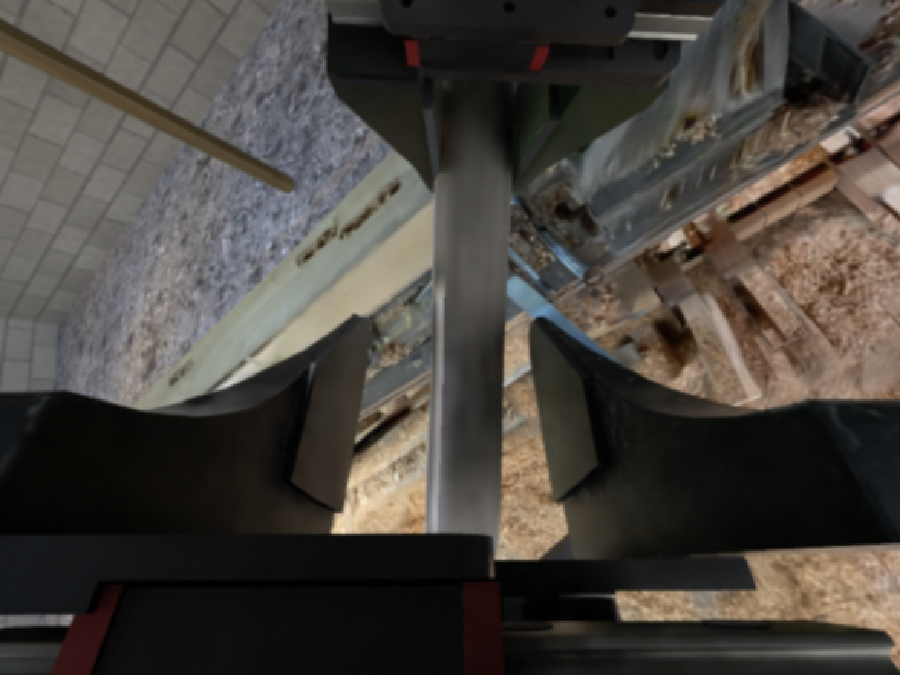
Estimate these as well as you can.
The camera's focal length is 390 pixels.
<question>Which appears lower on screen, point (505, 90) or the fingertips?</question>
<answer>the fingertips</answer>
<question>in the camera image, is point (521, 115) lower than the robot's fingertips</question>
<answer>no</answer>
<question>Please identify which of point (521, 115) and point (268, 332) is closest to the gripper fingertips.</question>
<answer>point (521, 115)</answer>
